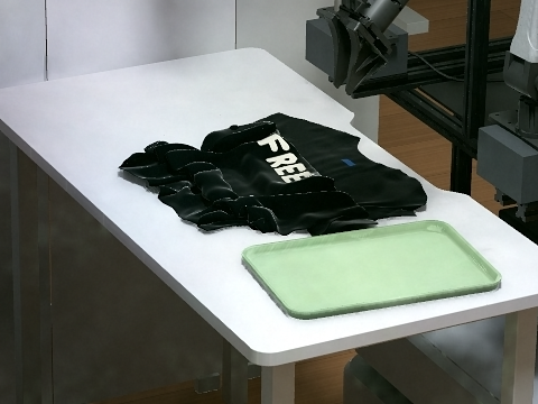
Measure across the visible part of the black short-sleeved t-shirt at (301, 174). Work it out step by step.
Real span ~ 52.4 cm
Edges: (121, 164), (420, 182)
Span in pixels = sqrt((420 - 121)**2 + (182 - 164)**2) = 300 px
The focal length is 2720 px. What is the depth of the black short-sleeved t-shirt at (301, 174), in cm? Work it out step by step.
Depth = focal length * real span / span in pixels = 2720 * 52.4 / 300 = 475.1 cm
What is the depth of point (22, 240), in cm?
513.8
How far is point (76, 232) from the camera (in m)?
5.315
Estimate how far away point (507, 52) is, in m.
4.517
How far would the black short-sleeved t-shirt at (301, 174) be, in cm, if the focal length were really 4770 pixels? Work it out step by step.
Depth = focal length * real span / span in pixels = 4770 * 52.4 / 300 = 833.2 cm
